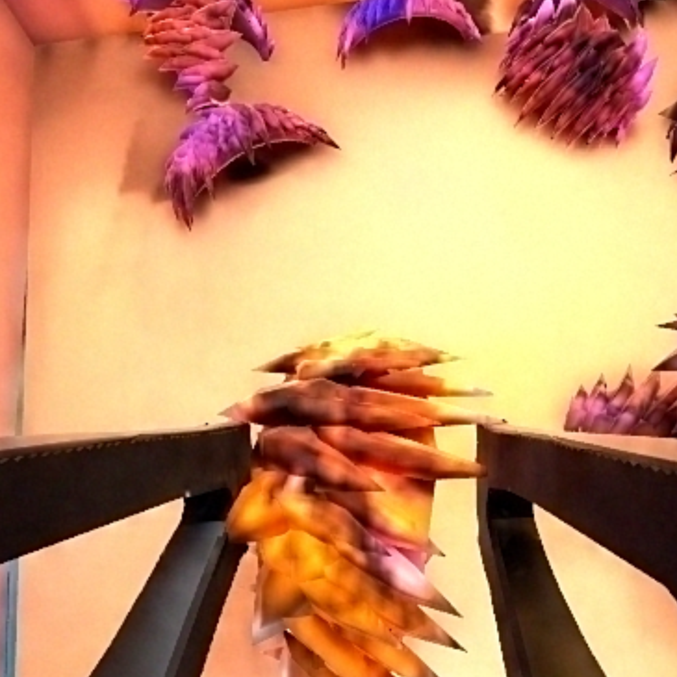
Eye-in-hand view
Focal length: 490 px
The spot at pixel (204, 258) is how far from the camera?
1: 19cm
2: 37cm
1
Depth to the spot at pixel (383, 585), please.
1: 21cm
2: 7cm
3: 12cm
4: 4cm
2
So how far away from us is the spot at pixel (138, 167) in this picture?
1: 44cm
2: 178cm
3: 22cm
4: 88cm
3
which one closer to camera, the spot at pixel (355, 204) or the spot at pixel (38, 579)?
1: the spot at pixel (38, 579)
2: the spot at pixel (355, 204)
1
Depth order question: does the spot at pixel (56, 188) come after the spot at pixel (581, 622) going away from the camera?
1: Yes
2: No
1
How long would a straight line from the spot at pixel (383, 585) to the spot at pixel (355, 204) be?
1: 9cm
2: 16cm
2
